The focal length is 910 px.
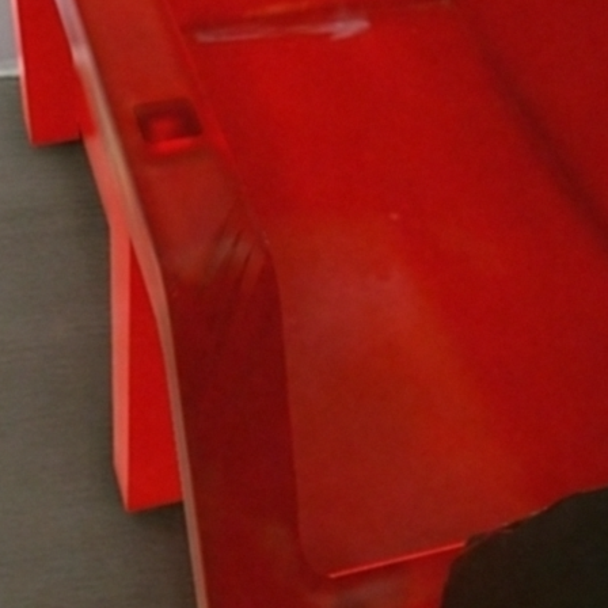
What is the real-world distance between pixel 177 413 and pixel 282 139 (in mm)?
127

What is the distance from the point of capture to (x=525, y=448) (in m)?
0.164

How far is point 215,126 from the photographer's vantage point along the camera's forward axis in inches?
3.55

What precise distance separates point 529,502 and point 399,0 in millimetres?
134

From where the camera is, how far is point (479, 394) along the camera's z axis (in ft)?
0.555

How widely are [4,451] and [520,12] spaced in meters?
0.146

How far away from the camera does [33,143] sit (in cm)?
19.3

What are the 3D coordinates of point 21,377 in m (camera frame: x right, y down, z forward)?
(-0.051, 0.013, 0.158)

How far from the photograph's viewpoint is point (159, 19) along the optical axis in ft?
0.324

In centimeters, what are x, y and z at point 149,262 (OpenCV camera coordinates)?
(-1.4, -0.4, 8.3)

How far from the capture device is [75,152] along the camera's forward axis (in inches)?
7.68

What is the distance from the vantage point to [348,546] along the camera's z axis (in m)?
0.146

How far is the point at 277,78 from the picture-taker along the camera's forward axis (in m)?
0.215

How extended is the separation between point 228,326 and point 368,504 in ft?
0.257

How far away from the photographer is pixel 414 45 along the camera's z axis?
229mm

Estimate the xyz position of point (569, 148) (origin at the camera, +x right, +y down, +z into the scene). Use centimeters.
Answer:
(5.4, -3.2, 20.6)
